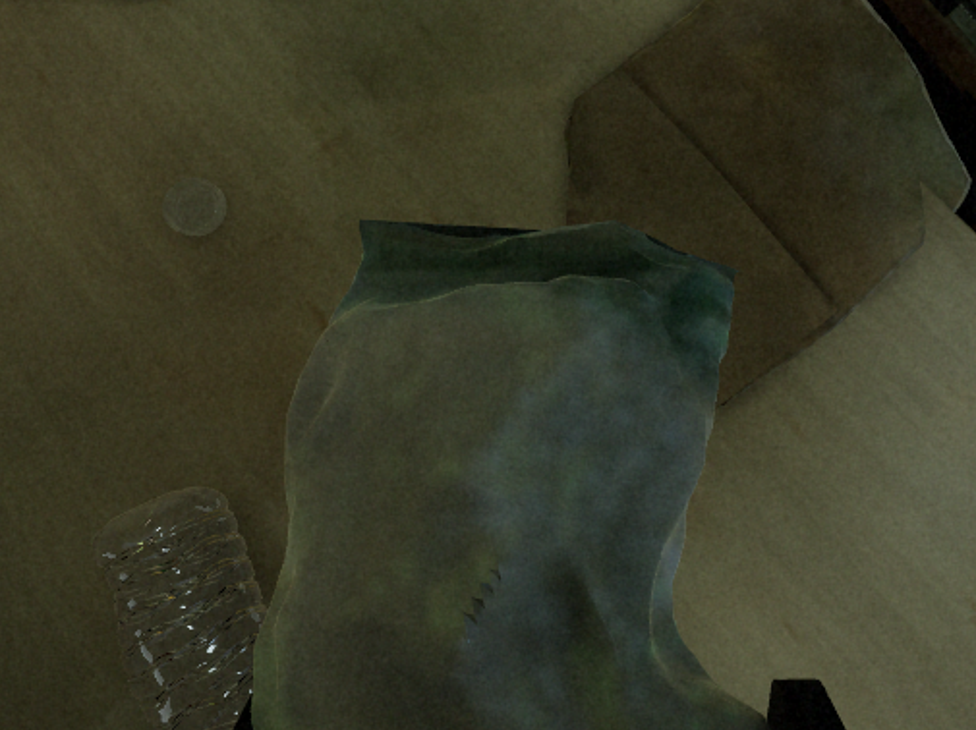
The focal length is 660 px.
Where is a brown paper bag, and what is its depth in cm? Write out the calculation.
Position in the image: (735, 91)
Endpoints: (655, 36), (866, 297)
Apparent size = √((866 - 655)² + (297 - 36)²) = 336 px
Physical size ≈ 17.2 cm
Distance from the camera = focal length · physical size / apparent size = 660 · 17.2 / 336 = 33.8 cm
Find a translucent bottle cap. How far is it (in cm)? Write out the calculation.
Position in the image: (190, 205)
Endpoints: (162, 206), (226, 206)
Apparent size = 226 - 162 = 64 px
Physical size ≈ 3.3 cm
Distance from the camera = focal length · physical size / apparent size = 660 · 3.3 / 64 = 34.0 cm
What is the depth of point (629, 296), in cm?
11.2
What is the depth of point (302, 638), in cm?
8.3
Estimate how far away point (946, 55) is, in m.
0.497
